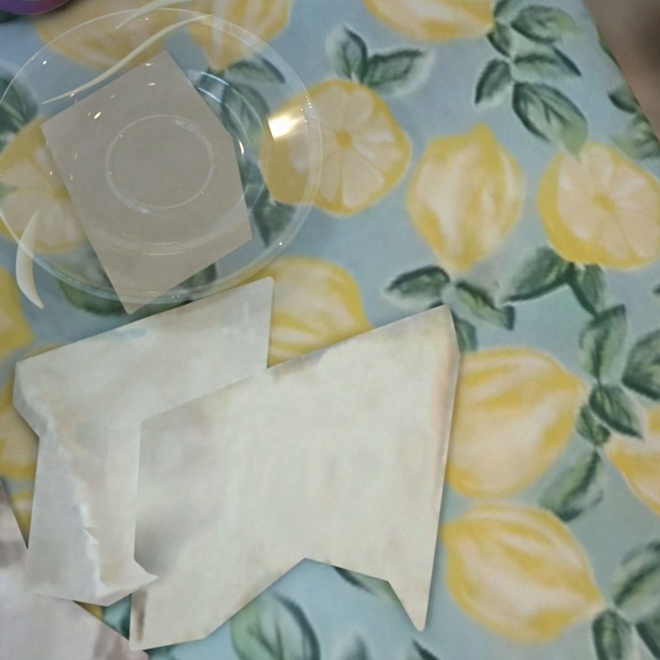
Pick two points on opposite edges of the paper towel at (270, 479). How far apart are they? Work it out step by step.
Physical span ~ 15.3 cm
Edge pixels: (137, 489), (445, 466)
Span in pixels = sqrt((445 - 137)**2 + (489 - 466)**2) = 309 px
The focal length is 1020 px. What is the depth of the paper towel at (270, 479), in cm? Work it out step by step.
Distance = focal length * physical span / span in pixels = 1020 * 15.3 / 309 = 50.5 cm
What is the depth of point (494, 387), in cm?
53.6
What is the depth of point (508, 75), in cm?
59.0
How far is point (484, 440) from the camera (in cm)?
52.7
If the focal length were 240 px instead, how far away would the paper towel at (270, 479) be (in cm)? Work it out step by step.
Distance = focal length * physical span / span in pixels = 240 * 15.3 / 309 = 11.9 cm
